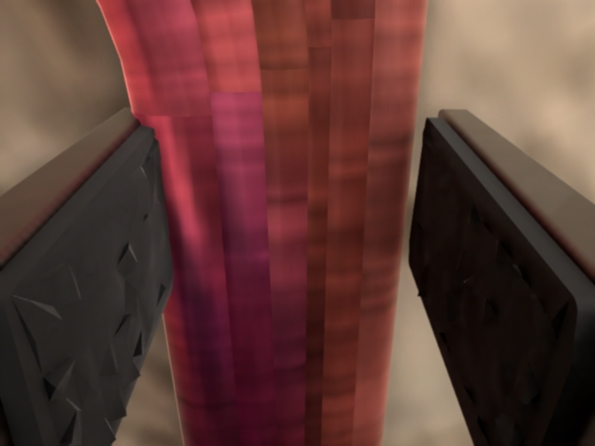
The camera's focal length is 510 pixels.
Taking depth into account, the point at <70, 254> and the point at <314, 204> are 3.8 cm apart.
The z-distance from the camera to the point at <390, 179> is 7.3 cm.
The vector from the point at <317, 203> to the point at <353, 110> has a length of 1.4 cm.
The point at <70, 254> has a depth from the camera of 4.0 cm.
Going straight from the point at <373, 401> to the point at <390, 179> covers 4.2 cm.
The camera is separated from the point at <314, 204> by 7.2 cm.
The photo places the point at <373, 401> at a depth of 9.0 cm.
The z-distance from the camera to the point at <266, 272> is 7.5 cm.
